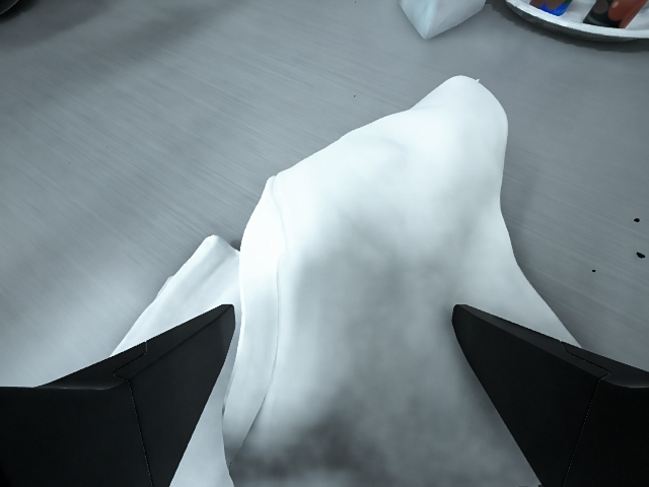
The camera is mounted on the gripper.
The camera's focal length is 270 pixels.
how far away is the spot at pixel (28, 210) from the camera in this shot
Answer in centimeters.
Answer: around 19.0 cm
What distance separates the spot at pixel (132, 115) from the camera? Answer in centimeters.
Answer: around 23.7 cm
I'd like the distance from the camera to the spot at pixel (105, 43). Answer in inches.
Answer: around 11.5 in
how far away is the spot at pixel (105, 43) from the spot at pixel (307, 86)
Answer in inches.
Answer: around 9.2 in
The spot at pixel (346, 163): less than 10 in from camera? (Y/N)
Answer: Y
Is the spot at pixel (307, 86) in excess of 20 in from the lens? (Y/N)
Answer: N
